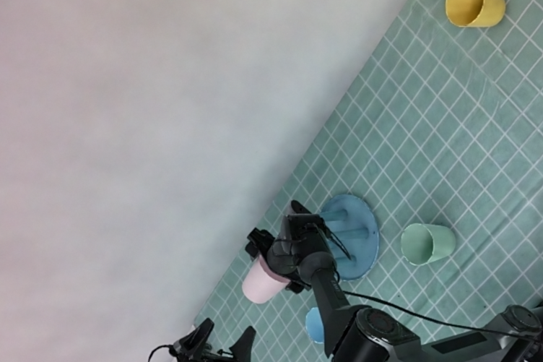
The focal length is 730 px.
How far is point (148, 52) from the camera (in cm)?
116.0
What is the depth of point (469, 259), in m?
1.332
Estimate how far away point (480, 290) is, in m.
1.323
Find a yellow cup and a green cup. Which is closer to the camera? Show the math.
Yellow cup: at (466, 12), depth ≈ 125.3 cm
Green cup: at (427, 242), depth ≈ 137.8 cm
Compare the depths: 125.3 < 137.8
Answer: yellow cup
